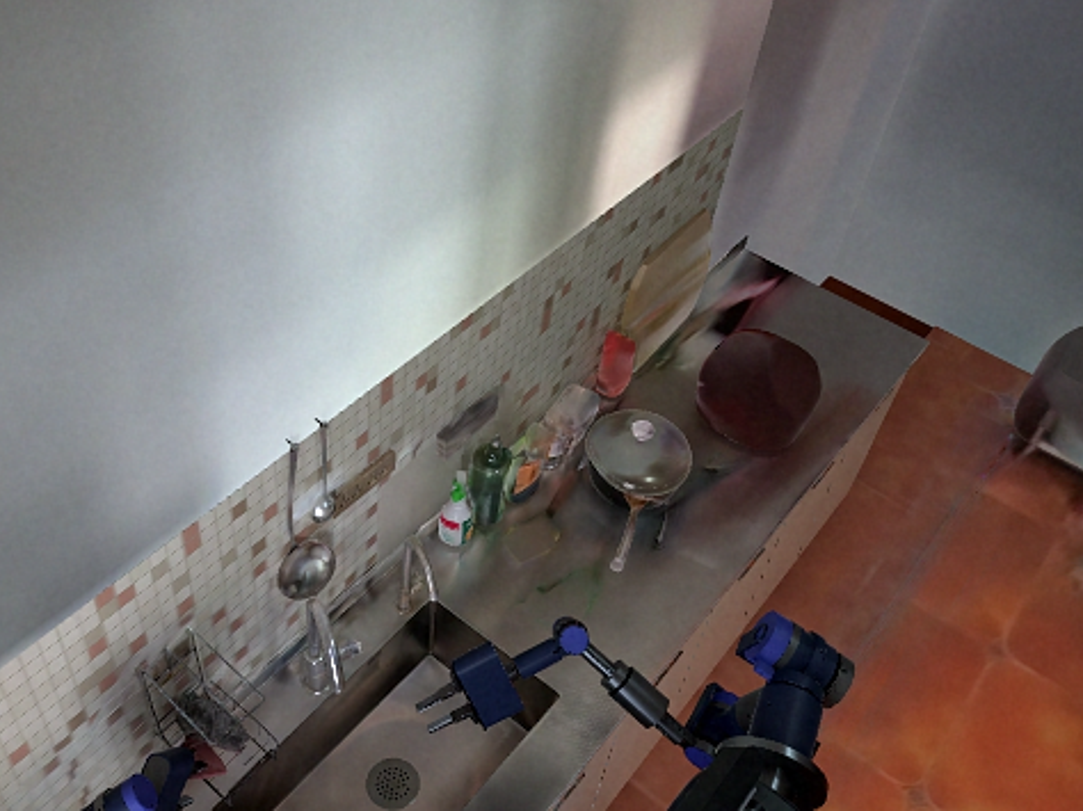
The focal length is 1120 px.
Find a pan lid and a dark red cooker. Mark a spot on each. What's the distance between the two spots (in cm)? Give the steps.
Pan lid: pixel (620, 444), depth ≈ 261.7 cm
Dark red cooker: pixel (752, 400), depth ≈ 272.8 cm
Offset across the image ≈ 35.2 cm
Depth offset = 272.8 − 261.7 = 11.1 cm
Distance = √(offset across the image² + depth offset²) = √(35.2² + 11.1²) = 36.9 cm
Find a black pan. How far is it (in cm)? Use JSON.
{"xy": [618, 496], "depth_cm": 261.1}
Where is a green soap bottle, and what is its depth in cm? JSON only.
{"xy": [496, 464], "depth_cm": 244.8}
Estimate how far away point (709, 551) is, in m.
2.590
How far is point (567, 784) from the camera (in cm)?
216.3
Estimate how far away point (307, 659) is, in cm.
218.8
